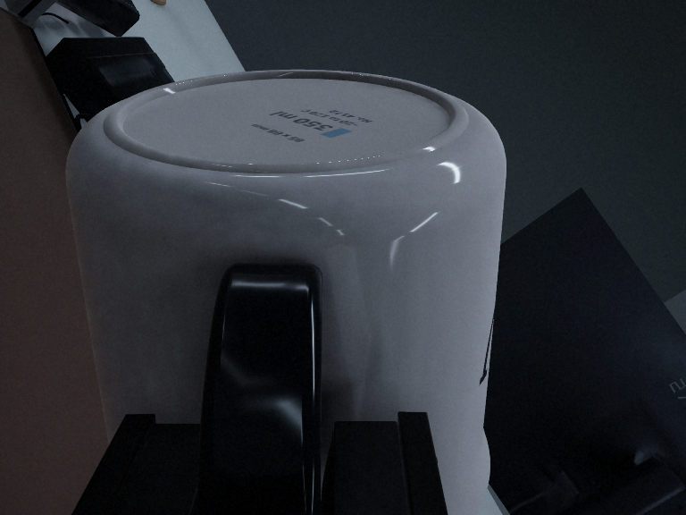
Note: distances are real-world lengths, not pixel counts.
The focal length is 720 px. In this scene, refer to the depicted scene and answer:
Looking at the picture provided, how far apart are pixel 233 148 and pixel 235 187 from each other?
1.8cm

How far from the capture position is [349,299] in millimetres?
117

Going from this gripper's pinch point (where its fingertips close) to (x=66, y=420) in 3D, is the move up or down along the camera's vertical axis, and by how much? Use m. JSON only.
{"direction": "down", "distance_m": 0.090}

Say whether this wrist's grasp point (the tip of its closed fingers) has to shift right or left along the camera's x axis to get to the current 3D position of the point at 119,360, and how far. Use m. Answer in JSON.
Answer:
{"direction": "left", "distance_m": 0.030}

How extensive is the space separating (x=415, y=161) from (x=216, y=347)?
4.7 centimetres

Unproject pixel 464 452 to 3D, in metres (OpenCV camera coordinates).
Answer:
(0.026, 0.041, 0.153)

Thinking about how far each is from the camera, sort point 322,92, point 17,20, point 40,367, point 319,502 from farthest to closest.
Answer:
1. point 17,20
2. point 40,367
3. point 322,92
4. point 319,502

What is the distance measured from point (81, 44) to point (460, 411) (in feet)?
3.00

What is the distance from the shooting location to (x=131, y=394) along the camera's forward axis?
0.14m

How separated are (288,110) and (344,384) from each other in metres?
0.06

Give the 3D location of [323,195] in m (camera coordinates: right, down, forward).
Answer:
(-0.003, -0.010, 0.111)

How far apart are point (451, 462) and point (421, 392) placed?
0.03 m

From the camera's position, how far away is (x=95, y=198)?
0.12 meters

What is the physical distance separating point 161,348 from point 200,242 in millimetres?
24

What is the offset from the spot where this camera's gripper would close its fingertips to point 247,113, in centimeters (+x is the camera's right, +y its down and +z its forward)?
(-0.8, -6.5, 2.7)

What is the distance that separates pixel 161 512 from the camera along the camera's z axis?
0.10 m

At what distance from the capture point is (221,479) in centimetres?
9.0

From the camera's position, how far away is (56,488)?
509mm

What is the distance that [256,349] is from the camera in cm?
9.6

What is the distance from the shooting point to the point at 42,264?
651 millimetres

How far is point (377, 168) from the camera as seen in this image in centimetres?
11.7

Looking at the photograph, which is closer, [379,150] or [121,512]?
[121,512]

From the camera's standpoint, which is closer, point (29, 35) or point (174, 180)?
point (174, 180)

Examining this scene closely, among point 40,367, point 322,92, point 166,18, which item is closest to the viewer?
point 322,92

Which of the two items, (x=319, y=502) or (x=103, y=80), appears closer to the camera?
(x=319, y=502)

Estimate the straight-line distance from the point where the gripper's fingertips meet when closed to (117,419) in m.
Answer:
0.04

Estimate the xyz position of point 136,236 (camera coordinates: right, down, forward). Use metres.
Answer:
(-0.033, -0.003, 0.117)
